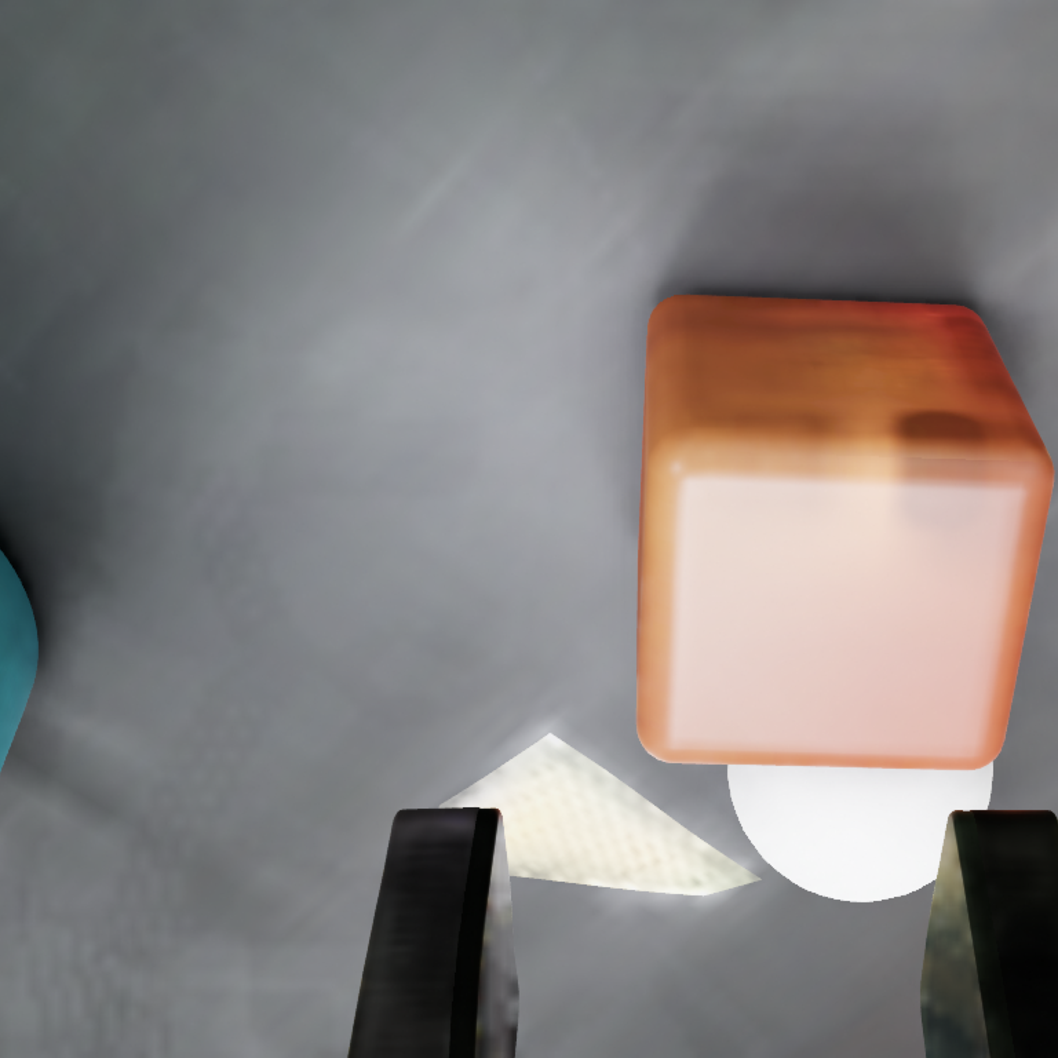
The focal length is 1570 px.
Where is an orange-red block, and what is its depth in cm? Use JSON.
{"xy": [909, 441], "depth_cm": 17.9}
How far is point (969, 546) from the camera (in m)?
0.182
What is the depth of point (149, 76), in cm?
20.4
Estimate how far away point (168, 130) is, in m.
0.208
